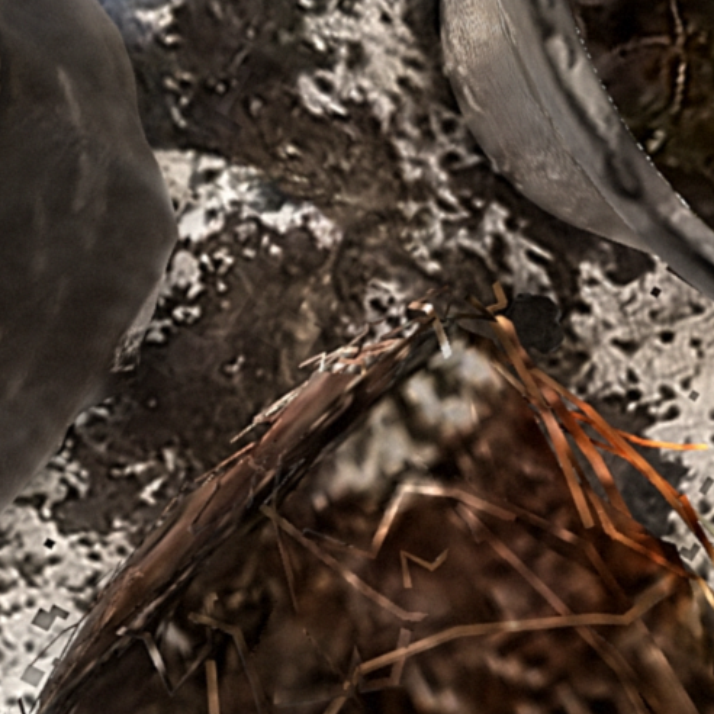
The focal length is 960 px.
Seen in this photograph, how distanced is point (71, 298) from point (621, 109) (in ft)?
0.445

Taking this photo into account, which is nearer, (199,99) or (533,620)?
(533,620)

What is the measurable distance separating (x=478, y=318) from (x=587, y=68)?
0.055 meters

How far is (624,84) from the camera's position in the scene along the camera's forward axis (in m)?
0.229

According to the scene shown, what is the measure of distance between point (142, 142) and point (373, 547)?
137mm

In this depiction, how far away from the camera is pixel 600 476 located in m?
0.144

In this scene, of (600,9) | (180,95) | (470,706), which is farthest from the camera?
(180,95)

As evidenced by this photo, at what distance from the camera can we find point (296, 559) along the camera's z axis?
129 mm

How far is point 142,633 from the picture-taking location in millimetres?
126

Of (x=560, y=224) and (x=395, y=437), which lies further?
(x=560, y=224)

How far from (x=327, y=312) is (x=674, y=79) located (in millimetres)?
135

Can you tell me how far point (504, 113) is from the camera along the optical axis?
0.252 m

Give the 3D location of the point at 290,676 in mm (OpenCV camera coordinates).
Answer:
(-9, 41, 123)

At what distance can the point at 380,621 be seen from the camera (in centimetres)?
12.7

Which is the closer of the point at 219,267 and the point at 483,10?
the point at 483,10

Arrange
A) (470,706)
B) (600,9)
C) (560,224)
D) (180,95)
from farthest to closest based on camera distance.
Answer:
1. (560,224)
2. (180,95)
3. (600,9)
4. (470,706)

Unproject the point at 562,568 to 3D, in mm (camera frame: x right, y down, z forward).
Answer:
(26, 27, 124)

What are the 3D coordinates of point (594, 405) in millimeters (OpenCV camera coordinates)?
(82, 17, 336)

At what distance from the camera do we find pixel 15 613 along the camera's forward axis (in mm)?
323

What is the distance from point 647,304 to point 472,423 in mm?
223

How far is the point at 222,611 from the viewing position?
0.132m

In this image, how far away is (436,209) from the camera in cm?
32.2
